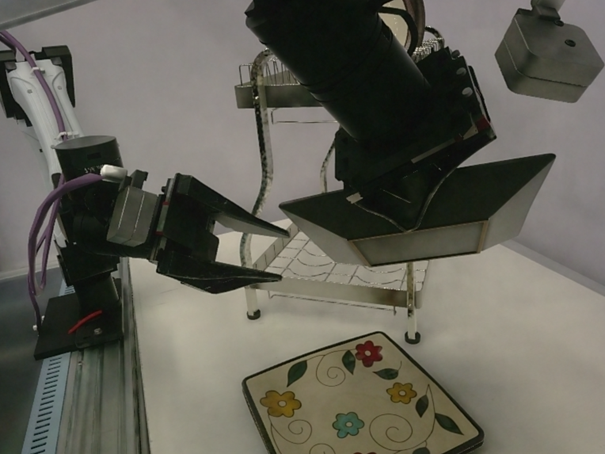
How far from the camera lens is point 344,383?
58.1cm

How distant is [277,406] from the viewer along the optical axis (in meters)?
0.555

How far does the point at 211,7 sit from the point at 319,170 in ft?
1.512

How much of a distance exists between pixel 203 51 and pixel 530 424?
36.13 inches

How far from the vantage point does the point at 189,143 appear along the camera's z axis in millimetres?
1074

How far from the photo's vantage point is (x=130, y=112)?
3.302 ft

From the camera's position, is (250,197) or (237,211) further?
(250,197)

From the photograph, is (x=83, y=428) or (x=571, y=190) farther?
(x=571, y=190)

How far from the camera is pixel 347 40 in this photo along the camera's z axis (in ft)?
0.770

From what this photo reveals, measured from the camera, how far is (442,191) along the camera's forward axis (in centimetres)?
35.0

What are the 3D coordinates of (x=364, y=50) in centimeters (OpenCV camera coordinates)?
(3.2, -9.2, 24.1)

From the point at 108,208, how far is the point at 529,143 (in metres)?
0.735

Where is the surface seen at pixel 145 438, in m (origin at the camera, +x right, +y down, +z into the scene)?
(-0.195, 0.263, 0.572)

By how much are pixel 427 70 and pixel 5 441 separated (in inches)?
25.00

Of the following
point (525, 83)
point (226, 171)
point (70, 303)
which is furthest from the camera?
point (226, 171)

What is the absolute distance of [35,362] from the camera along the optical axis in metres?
0.705

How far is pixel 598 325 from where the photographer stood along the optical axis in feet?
2.201
